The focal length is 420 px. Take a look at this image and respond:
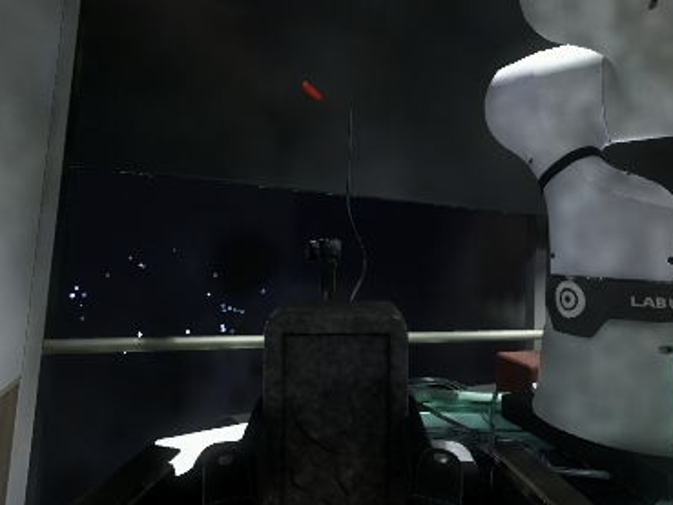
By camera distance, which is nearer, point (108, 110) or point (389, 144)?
point (108, 110)

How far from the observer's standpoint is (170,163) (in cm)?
109.4

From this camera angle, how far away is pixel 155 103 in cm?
107.8

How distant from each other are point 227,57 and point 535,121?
3.200ft

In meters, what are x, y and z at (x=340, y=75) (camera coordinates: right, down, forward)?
(0.013, -0.550, 1.251)

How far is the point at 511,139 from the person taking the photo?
450mm

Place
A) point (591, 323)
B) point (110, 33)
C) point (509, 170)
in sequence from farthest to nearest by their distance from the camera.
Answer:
1. point (509, 170)
2. point (110, 33)
3. point (591, 323)

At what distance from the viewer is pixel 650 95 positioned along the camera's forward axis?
349 mm

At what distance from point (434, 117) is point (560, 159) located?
1.05 m

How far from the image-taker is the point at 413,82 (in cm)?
133.9

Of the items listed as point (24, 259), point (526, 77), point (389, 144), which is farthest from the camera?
point (389, 144)

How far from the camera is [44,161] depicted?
0.85 meters

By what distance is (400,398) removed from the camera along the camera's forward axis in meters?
0.15

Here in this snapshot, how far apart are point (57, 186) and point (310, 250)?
701 mm

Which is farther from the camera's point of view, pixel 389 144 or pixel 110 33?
pixel 389 144

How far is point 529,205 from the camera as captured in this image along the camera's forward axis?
1.51m

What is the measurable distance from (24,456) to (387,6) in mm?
1536

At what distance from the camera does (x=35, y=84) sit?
2.492 feet

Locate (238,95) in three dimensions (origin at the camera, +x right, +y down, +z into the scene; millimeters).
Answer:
(-276, -444, 1148)

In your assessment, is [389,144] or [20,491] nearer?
[20,491]

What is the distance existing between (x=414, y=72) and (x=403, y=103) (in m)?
0.12

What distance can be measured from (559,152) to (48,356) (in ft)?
4.15

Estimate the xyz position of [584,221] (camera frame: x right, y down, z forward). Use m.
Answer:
(0.233, -0.030, 0.384)
